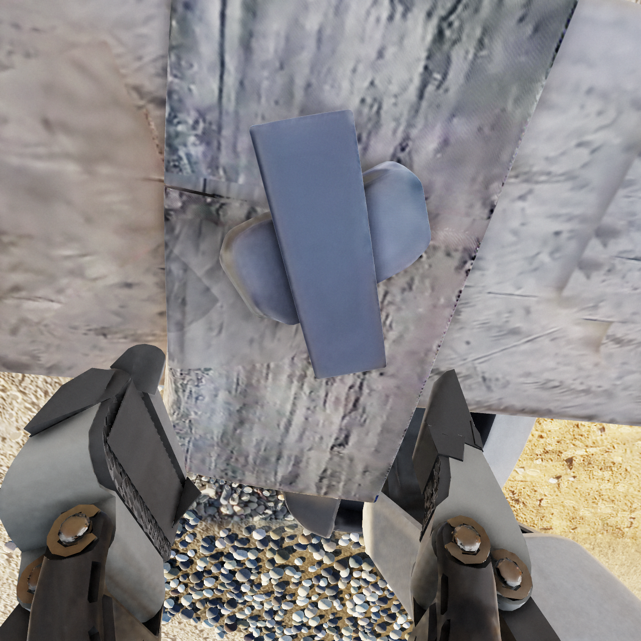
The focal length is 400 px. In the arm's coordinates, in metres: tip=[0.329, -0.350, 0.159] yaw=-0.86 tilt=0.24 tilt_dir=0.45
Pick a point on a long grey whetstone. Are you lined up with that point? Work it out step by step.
Long grey whetstone: pixel (301, 159)
Where the gripper would land: (298, 270)
Offset right in the picture ≈ 0.003 m
Offset up in the picture ≈ 0.056 m
Picture right, in the arm's axes = (cos(yaw), sin(yaw)) = (cos(-0.86), sin(-0.86)) = (0.652, -0.758)
Picture up, in the arm's axes = (-sin(yaw), cos(yaw)) = (0.758, 0.652)
Move = offset right · picture right + offset up · picture up = 0.003 · (0.652, -0.758) + 0.056 · (0.758, 0.652) = (0.044, 0.034) m
Target = tip + move = (0.329, -0.350) + (0.044, 0.034) = (0.373, -0.316) m
Distance to move = √(0.044² + 0.034²) = 0.056 m
Lined up (within 0.02 m)? 0.056 ≥ 0.02, so no
